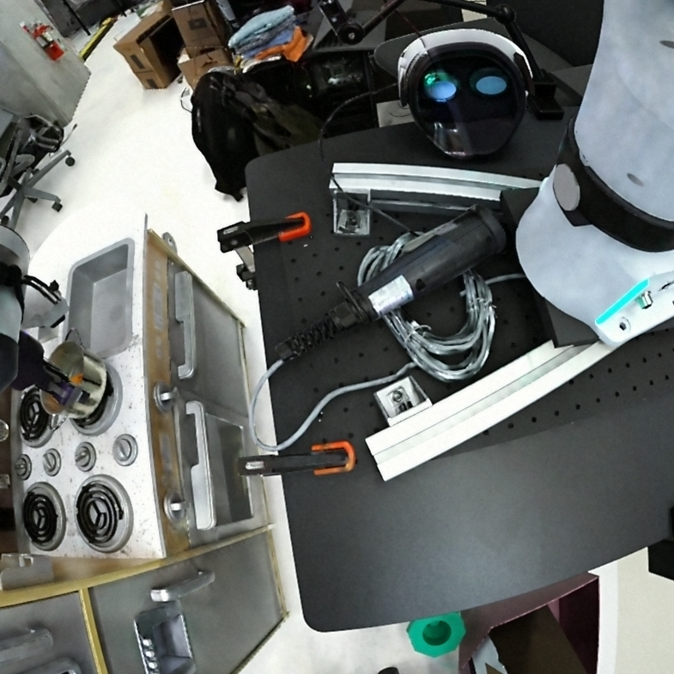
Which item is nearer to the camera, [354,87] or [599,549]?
[599,549]

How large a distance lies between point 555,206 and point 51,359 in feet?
2.41

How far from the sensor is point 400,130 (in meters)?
0.50

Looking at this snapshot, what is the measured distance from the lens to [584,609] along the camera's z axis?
0.65m

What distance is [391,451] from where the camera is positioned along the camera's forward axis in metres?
0.33

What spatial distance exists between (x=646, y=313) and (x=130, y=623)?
690mm

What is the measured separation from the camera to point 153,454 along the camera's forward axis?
563 mm

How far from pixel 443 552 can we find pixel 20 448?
790 millimetres

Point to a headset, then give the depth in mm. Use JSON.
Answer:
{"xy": [476, 69], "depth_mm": 378}

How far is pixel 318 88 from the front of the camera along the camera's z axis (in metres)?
1.21

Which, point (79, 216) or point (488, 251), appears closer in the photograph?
point (488, 251)

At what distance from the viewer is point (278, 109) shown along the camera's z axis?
1.11 meters

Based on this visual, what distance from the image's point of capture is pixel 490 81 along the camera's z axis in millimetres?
385

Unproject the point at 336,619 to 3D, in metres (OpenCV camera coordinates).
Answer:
(0.004, 0.271, 0.313)

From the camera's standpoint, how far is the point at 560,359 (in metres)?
0.33

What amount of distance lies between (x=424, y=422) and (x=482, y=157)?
363 mm

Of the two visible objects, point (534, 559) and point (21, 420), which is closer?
point (534, 559)

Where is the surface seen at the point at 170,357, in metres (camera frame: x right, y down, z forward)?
(-0.321, 0.037, 0.715)
